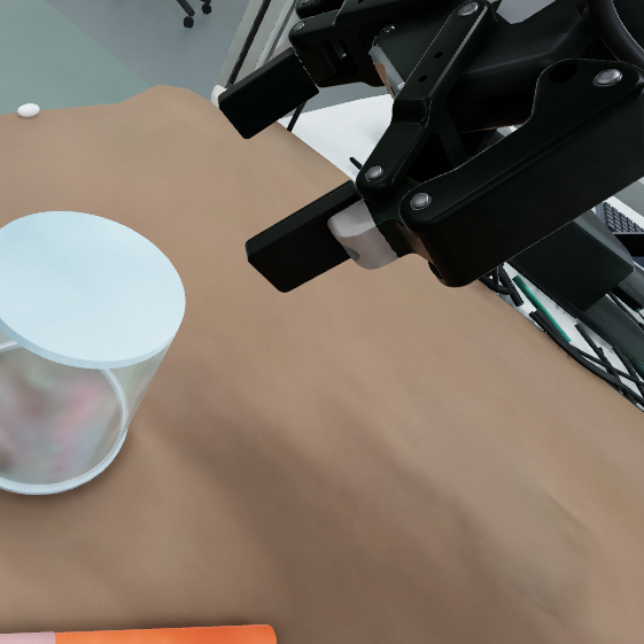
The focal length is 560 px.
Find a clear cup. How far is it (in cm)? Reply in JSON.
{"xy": [20, 390], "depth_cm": 20.8}
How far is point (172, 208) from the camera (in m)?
0.46
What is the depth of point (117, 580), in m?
0.24
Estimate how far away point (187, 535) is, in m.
0.27
